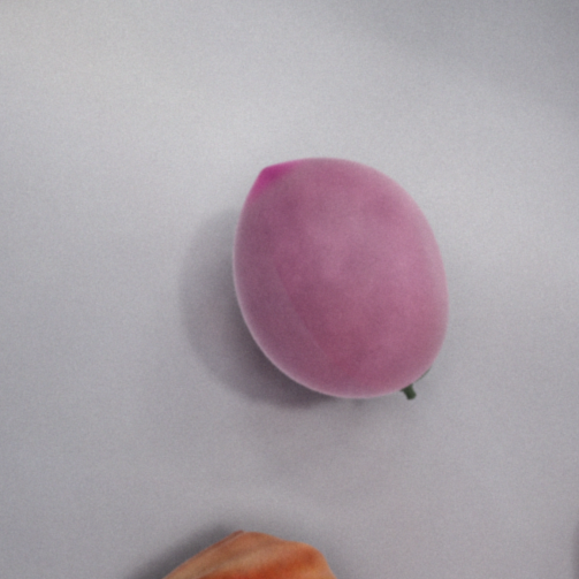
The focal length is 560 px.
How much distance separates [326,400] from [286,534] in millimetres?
39

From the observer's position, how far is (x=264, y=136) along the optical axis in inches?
7.65

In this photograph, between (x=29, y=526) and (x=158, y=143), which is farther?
(x=158, y=143)

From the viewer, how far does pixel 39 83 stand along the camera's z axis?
0.580 feet

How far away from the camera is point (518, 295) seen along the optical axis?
0.21 metres

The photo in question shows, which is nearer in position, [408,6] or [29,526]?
[29,526]

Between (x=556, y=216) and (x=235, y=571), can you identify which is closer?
(x=235, y=571)

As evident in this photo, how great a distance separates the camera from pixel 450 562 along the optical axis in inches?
6.75

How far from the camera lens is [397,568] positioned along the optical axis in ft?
0.55

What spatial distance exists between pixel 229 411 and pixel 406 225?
0.248ft

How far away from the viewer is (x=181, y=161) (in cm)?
18.3

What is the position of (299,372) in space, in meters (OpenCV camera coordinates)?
(0.003, 0.020, 0.135)

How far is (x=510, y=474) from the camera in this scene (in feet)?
0.61

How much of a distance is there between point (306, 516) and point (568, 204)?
160mm

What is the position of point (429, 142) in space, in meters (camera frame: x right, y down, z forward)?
(0.054, -0.057, 0.214)

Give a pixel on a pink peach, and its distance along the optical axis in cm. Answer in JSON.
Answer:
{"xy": [343, 265], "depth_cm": 12.2}

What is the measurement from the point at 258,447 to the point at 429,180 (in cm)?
11.5

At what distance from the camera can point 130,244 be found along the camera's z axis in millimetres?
171
